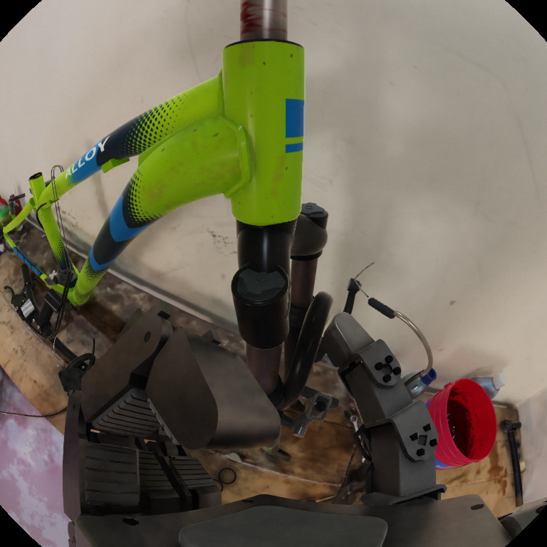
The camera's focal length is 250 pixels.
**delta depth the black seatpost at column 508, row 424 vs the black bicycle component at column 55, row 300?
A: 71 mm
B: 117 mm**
A: 71 mm

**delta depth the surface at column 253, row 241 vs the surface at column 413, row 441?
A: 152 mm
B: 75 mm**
B: 75 mm

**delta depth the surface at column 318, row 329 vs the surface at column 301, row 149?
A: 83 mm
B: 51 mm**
B: 51 mm

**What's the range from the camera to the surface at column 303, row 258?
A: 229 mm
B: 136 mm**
A: 229 mm

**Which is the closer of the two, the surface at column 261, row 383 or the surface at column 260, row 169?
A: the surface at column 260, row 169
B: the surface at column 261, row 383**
A: the surface at column 260, row 169

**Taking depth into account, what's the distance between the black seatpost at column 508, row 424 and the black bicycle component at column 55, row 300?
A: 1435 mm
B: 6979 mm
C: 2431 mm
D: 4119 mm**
A: 1435 mm

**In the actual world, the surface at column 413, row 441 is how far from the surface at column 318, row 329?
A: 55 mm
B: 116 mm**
B: 116 mm

